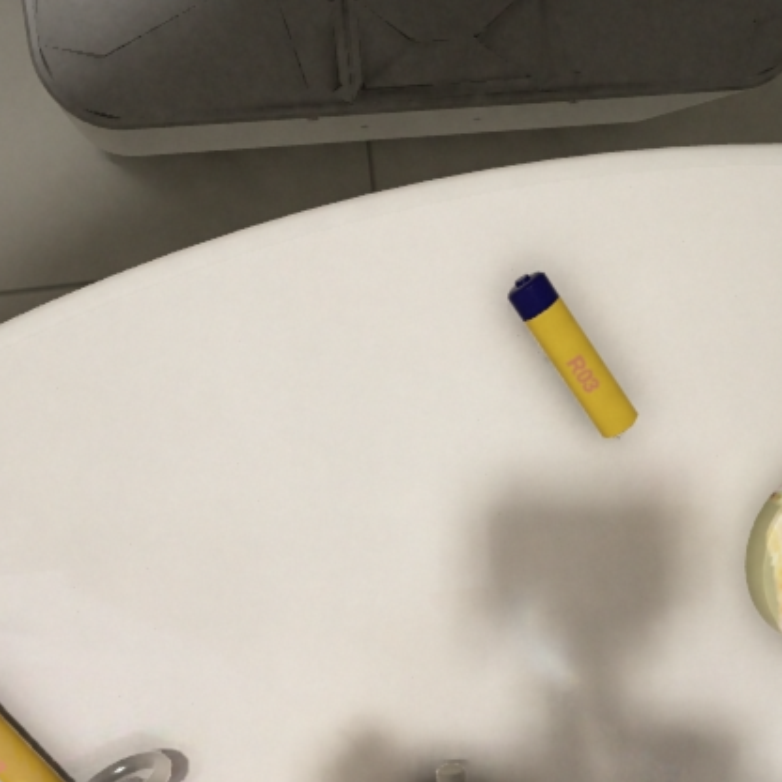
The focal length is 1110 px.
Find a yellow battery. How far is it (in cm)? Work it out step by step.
Location: (615, 405)
Endpoints: (520, 277), (623, 432)
Size in the image = √((623 - 520)² + (432 - 277)²) = 186 px
True size ≈ 4.2 cm
Depth = focal length × true size / size in the image = 1110 × 4.2 / 186 = 25.1 cm
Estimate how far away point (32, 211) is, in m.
0.896
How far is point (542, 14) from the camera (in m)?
0.703
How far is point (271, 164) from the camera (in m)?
0.923
